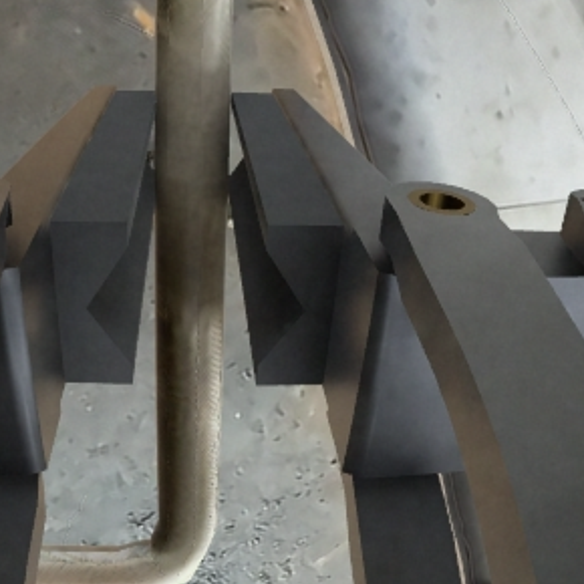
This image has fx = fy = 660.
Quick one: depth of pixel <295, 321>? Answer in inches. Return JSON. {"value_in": 2.7}
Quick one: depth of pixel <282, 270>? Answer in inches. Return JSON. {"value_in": 2.6}
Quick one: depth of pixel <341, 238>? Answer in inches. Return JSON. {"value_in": 2.5}
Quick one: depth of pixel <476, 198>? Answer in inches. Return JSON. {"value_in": 2.2}
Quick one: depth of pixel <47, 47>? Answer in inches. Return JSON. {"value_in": 10.2}
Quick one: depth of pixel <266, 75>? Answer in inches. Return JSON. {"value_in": 12.2}
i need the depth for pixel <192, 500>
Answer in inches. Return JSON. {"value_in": 5.3}
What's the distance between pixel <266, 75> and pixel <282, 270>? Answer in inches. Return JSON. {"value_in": 10.4}
